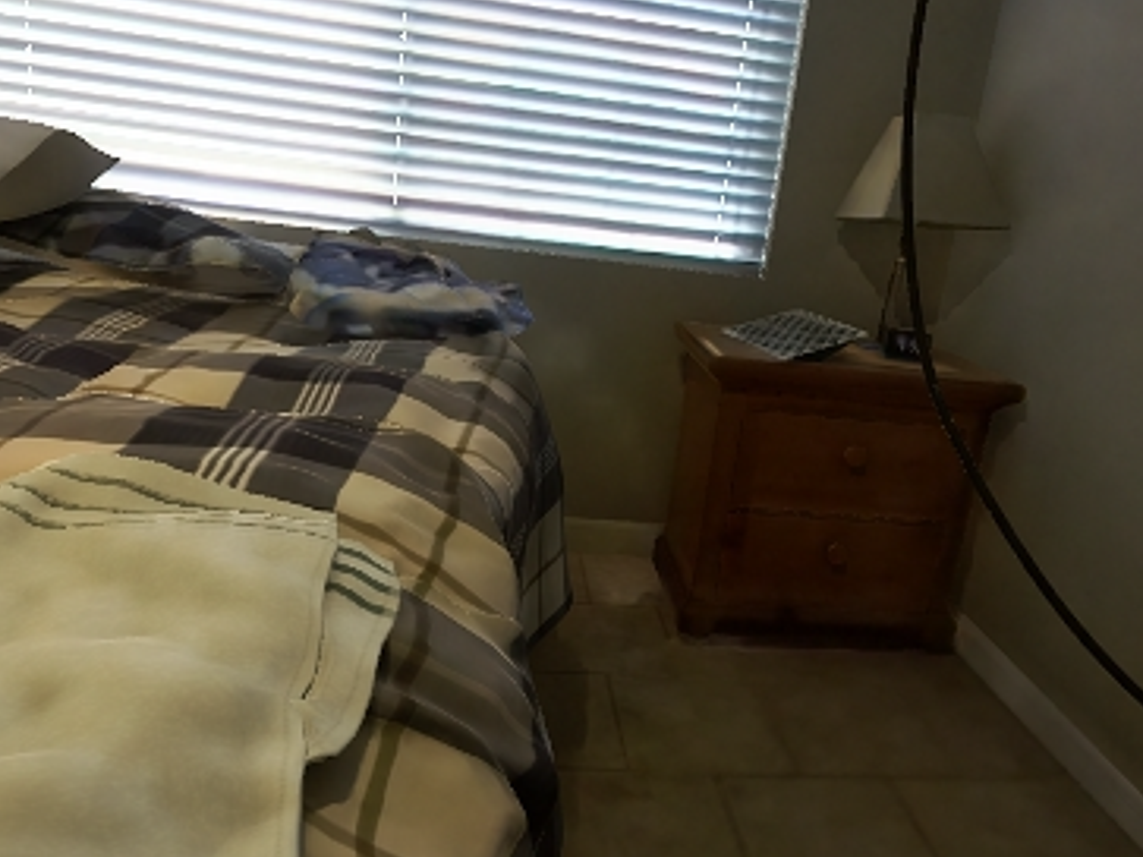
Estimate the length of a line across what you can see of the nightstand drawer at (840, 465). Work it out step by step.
Physical span ~ 47.6 cm
Opposite edges: (737, 457), (957, 476)
Span in the image = sqrt((957 - 737)**2 + (476 - 457)**2) = 221 px
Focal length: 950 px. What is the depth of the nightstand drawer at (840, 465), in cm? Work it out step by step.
Depth = focal length * physical span / span in the image = 950 * 47.6 / 221 = 204.6 cm
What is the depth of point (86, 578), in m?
0.465
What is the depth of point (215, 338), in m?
1.201
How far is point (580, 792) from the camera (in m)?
1.493
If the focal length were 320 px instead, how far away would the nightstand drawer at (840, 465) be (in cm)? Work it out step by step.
Depth = focal length * physical span / span in the image = 320 * 47.6 / 221 = 68.9 cm
